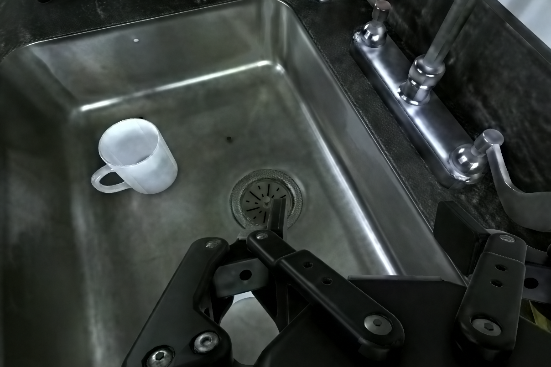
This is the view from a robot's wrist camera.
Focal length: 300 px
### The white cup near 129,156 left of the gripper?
Yes

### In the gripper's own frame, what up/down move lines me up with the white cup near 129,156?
49 mm down

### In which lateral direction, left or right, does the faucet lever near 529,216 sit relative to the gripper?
Right

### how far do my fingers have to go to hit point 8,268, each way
302 mm left; 98 mm down; 62 mm forward

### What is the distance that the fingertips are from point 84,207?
425 mm

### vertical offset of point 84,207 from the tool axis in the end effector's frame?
111 mm down

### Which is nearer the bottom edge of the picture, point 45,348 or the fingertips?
Point 45,348

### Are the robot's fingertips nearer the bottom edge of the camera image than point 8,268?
No

